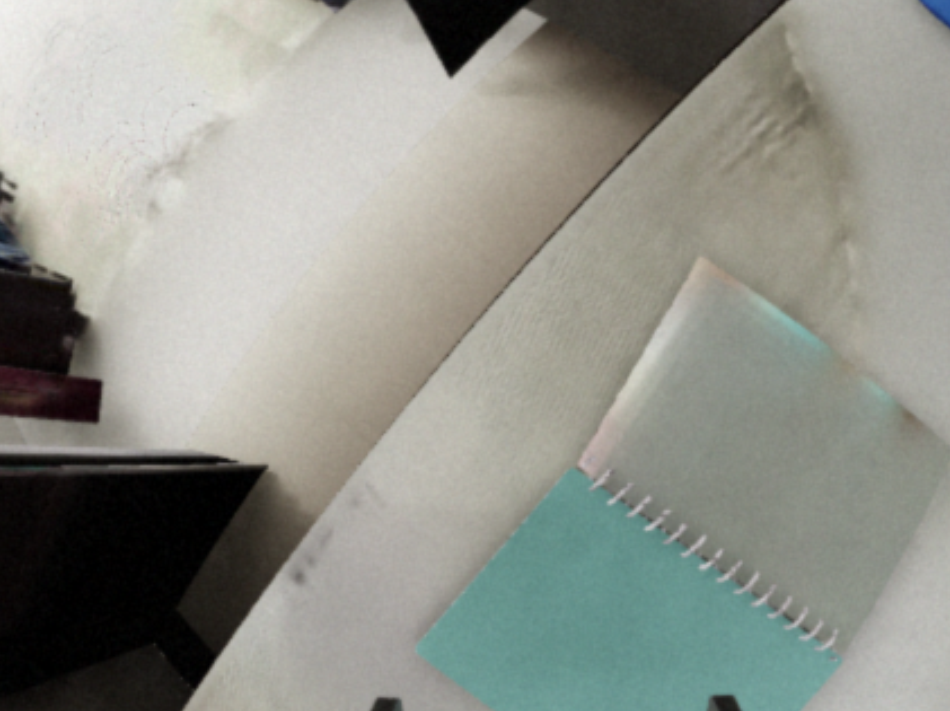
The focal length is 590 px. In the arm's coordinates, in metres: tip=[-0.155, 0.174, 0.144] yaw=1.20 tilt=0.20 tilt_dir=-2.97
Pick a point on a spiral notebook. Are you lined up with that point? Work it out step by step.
Spiral notebook: pixel (732, 479)
Where the gripper would land: (579, 610)
Offset right in the picture ≈ 0.075 m
Offset up in the picture ≈ 0.064 m
Picture right, in the arm's axes = (cos(yaw), sin(yaw)) = (cos(1.20), sin(1.20)) = (0.362, 0.932)
Picture up, in the arm's axes = (-sin(yaw), cos(yaw)) = (-0.932, 0.362)
Move = offset right × picture right + offset up × picture up = 0.075 × (0.362, 0.932) + 0.064 × (-0.932, 0.362) = (-0.032, 0.093) m
New position = tip + move = (-0.155, 0.174) + (-0.032, 0.093) = (-0.187, 0.267) m
Length of the move = √((-0.032)² + 0.093²) = 0.098 m
Lined up (within 0.02 m)? 0.098 ≥ 0.02, so no
